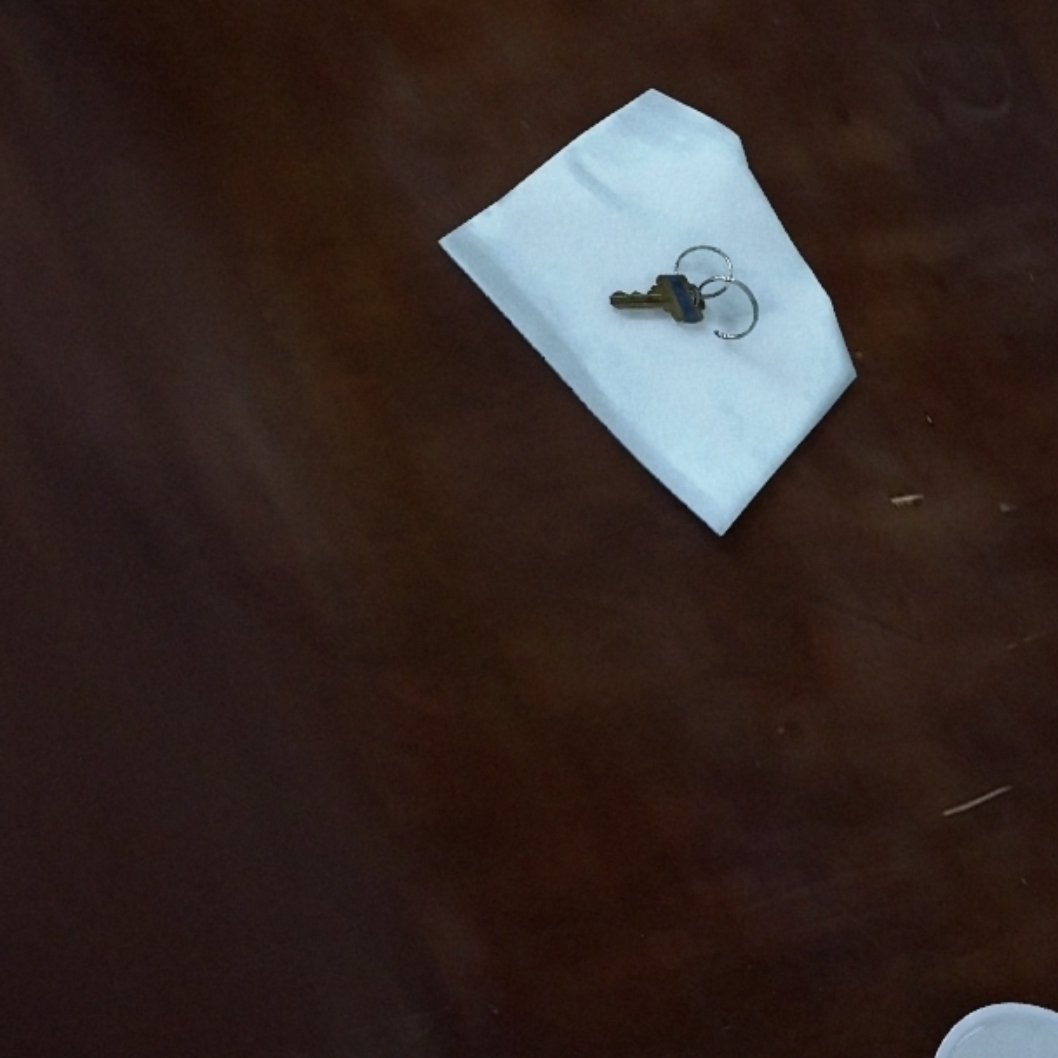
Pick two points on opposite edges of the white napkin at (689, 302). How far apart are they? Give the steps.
Physical size ≈ 14.3 cm
Edge pixels: (555, 154), (808, 433)
Apparent size = √((808 - 555)² + (433 - 154)²) = 377 px
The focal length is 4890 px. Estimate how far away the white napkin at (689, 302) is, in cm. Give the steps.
Distance = focal length × physical size / apparent size = 4890 × 14.3 / 377 = 185.5 cm
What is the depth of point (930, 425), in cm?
192.0
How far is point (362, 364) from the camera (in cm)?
171.6
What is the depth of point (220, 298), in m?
1.685
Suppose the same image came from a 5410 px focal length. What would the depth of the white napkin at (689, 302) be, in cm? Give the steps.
Distance = focal length × physical size / apparent size = 5410 × 14.3 / 377 = 205.2 cm
